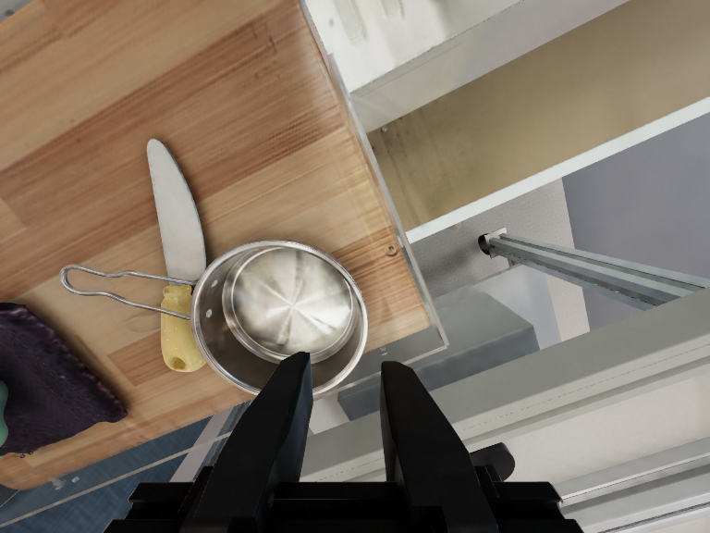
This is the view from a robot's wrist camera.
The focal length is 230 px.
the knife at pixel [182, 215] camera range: 0.13 m
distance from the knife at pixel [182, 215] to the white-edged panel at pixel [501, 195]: 0.25 m
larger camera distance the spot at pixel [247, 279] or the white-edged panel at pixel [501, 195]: the white-edged panel at pixel [501, 195]
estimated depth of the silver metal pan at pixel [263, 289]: 0.15 m
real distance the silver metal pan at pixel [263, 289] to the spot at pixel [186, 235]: 0.05 m
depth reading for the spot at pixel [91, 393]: 0.16 m
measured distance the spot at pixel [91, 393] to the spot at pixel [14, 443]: 0.09 m
